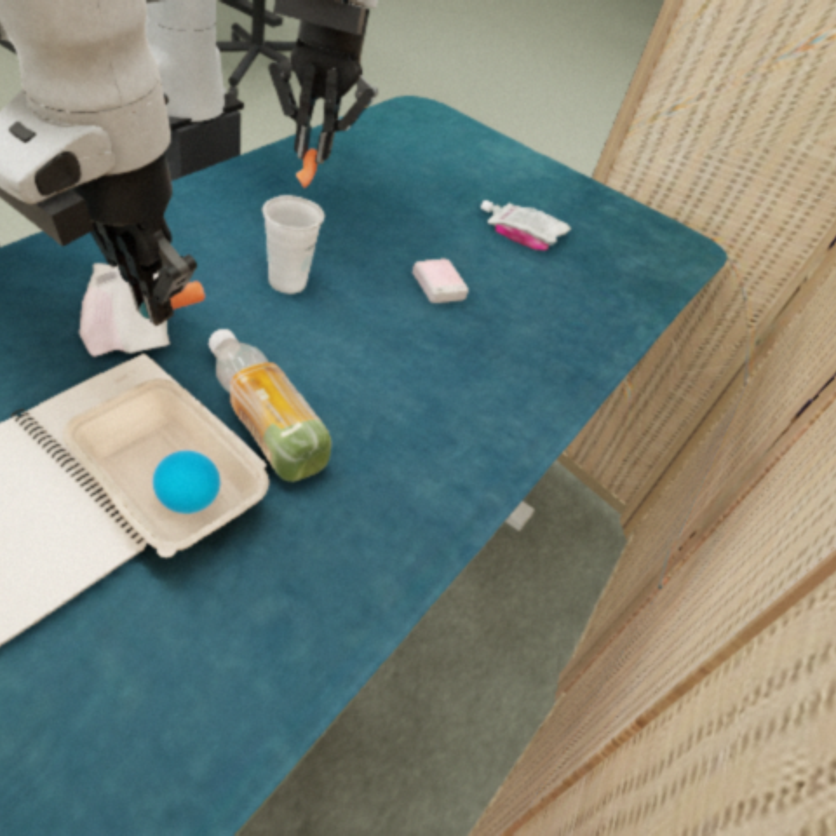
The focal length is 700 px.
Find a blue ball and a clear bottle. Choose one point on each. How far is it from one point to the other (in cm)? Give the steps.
Blue ball: at (197, 485), depth ≈ 63.2 cm
Clear bottle: at (300, 455), depth ≈ 68.3 cm
Offset across the image ≈ 9.1 cm
Depth offset = 68.3 − 63.2 = 5.1 cm
Distance = √(offset across the image² + depth offset²) = √(9.1² + 5.1²) = 10.4 cm
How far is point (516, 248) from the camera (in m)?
1.102
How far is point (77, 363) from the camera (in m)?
0.789
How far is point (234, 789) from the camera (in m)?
0.523
